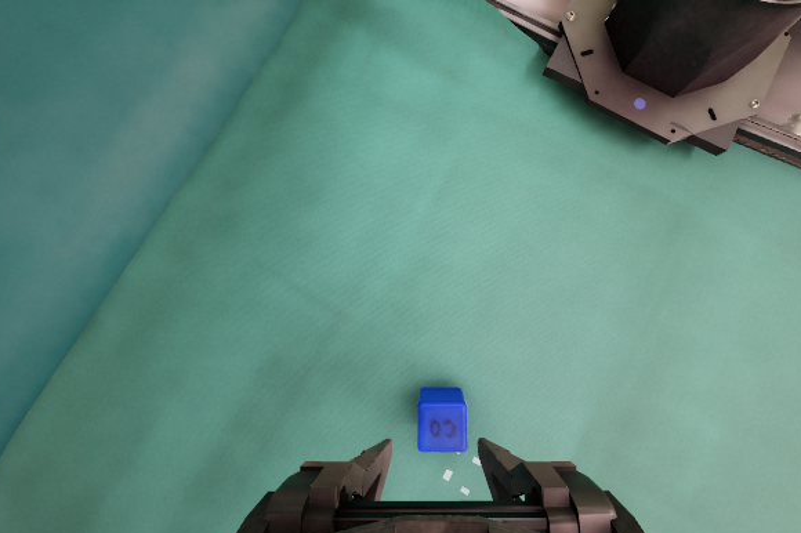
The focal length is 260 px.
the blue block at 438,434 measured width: 4 cm
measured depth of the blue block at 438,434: 20 cm
